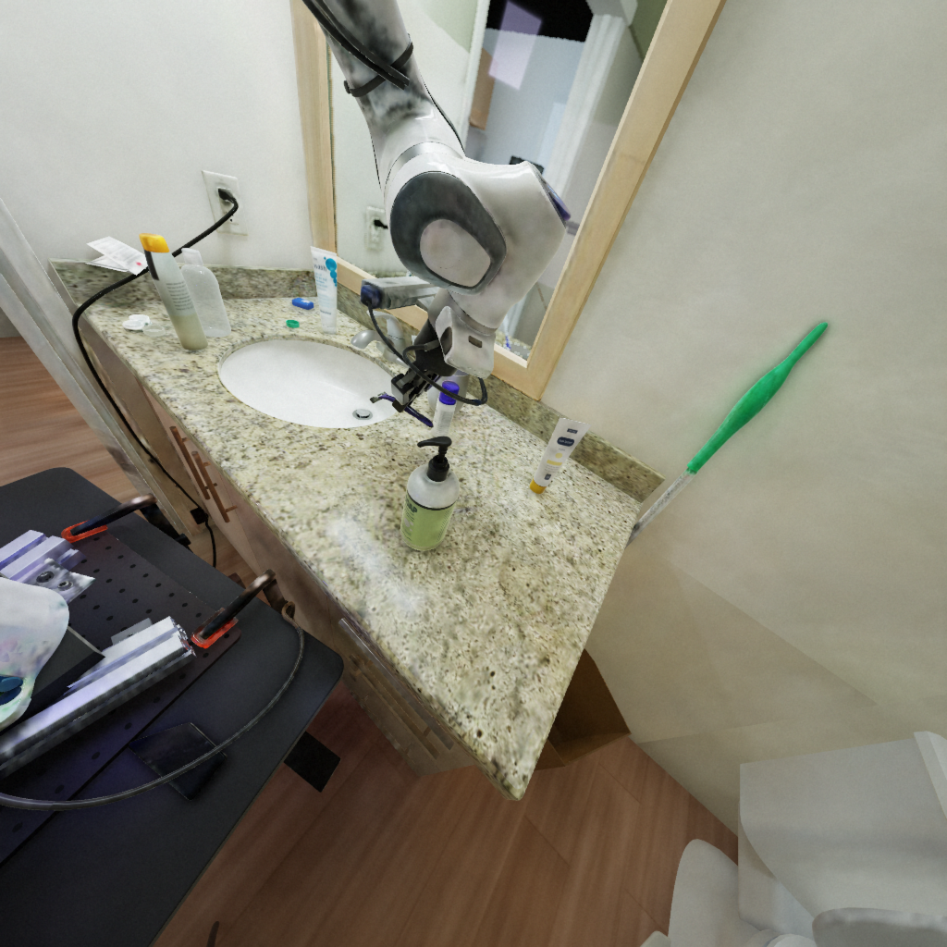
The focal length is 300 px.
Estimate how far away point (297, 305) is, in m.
0.906
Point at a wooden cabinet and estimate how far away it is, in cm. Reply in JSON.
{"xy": [403, 739], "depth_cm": 71.1}
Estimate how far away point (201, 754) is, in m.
0.312
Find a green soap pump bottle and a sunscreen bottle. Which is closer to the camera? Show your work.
Green soap pump bottle: at (425, 516), depth ≈ 37.3 cm
Sunscreen bottle: at (159, 270), depth ≈ 53.0 cm
Depths: 37.3 < 53.0
Closer: green soap pump bottle
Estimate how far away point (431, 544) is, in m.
0.420
